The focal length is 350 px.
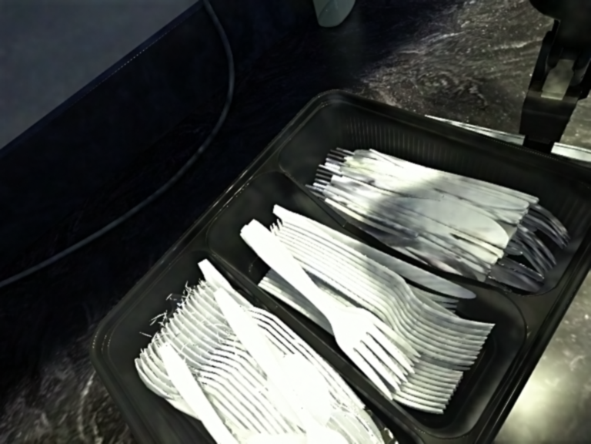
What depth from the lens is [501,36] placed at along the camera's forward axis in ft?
1.340

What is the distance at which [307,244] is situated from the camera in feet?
0.951

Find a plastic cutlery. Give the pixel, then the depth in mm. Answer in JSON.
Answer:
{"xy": [535, 212], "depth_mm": 246}

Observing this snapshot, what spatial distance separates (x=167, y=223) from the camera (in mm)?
410

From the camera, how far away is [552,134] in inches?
9.63

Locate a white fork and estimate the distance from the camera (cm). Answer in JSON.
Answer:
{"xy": [250, 338], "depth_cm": 23.9}

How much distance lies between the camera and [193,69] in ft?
1.569

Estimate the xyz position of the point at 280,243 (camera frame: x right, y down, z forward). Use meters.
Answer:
(-0.012, 0.017, 0.284)

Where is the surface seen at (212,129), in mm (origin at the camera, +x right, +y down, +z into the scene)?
(-112, -126, 477)

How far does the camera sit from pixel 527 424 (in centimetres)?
22.4

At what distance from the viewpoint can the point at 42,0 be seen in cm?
35.9

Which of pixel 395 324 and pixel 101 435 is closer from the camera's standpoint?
pixel 395 324

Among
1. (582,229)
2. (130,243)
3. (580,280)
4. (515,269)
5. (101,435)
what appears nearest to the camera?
(580,280)

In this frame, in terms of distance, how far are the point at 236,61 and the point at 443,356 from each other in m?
0.467

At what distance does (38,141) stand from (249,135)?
0.796 feet

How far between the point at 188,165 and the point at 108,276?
0.525 ft

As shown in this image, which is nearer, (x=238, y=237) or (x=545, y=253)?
(x=545, y=253)

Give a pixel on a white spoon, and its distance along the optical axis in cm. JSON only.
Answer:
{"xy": [208, 418], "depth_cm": 21.0}

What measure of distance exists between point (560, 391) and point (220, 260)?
251 millimetres

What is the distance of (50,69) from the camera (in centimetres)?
39.3
